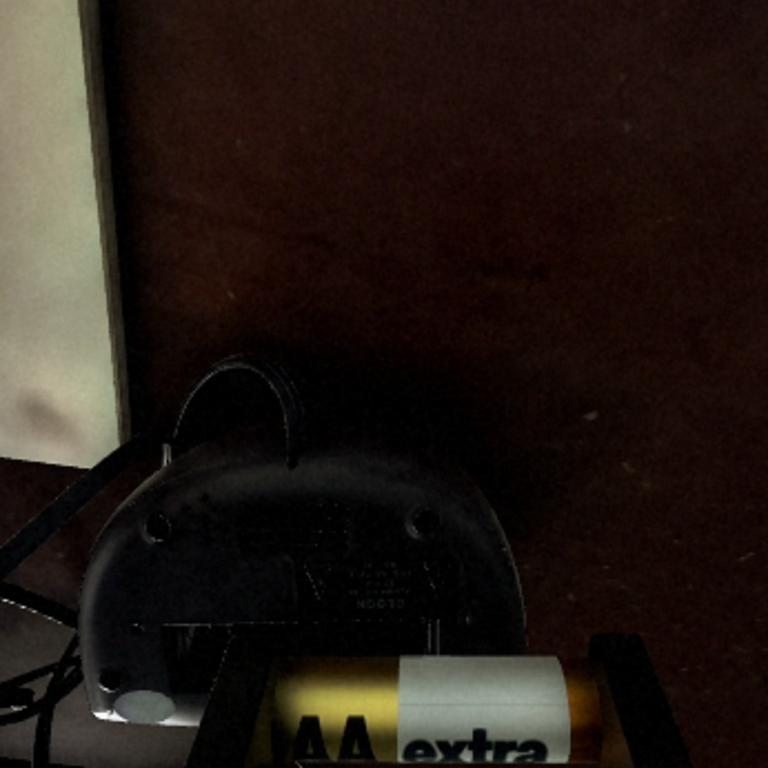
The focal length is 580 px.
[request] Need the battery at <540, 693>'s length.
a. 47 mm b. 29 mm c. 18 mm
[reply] a
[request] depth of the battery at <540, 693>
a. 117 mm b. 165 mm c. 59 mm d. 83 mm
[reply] d
